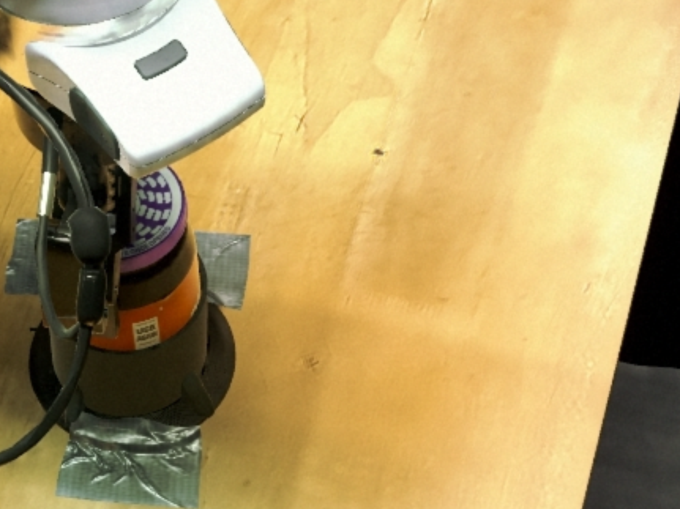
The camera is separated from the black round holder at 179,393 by 1.101 metres.
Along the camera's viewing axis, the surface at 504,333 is 1.141 metres out.
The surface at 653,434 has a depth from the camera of 2.103 metres.
